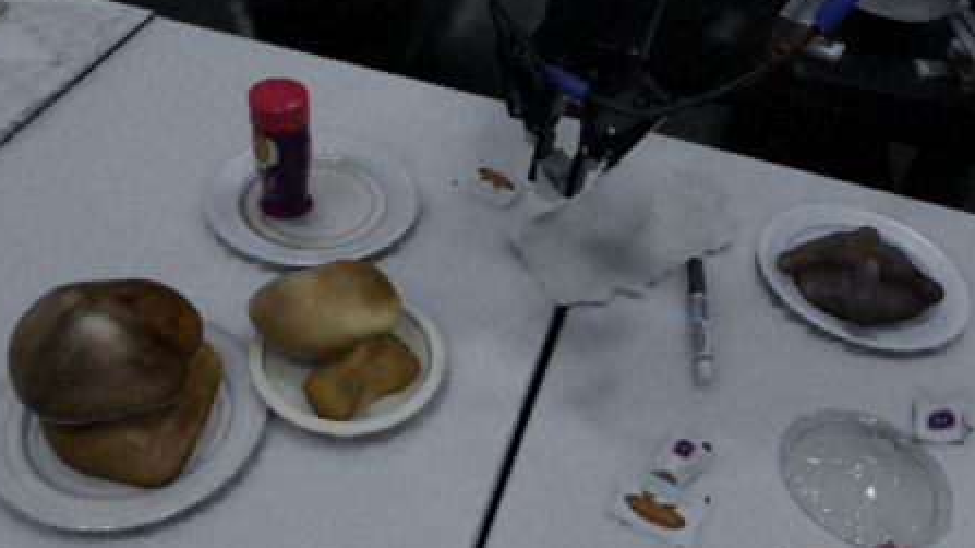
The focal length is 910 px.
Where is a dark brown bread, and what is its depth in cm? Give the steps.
Position in the image: (840, 265)
Endpoints: (812, 240), (907, 320)
Apparent size = sqrt((907 - 812)^2 + (320 - 240)^2) = 124 px
True size ≈ 10.7 cm
Depth = focal length * true size / apparent size = 910 * 10.7 / 124 = 78.5 cm
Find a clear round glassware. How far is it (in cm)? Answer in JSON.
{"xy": [864, 479], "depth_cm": 63.4}
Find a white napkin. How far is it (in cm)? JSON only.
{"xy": [653, 219], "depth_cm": 86.6}
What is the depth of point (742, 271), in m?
0.83
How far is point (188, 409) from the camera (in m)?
0.62
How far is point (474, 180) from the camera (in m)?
0.88
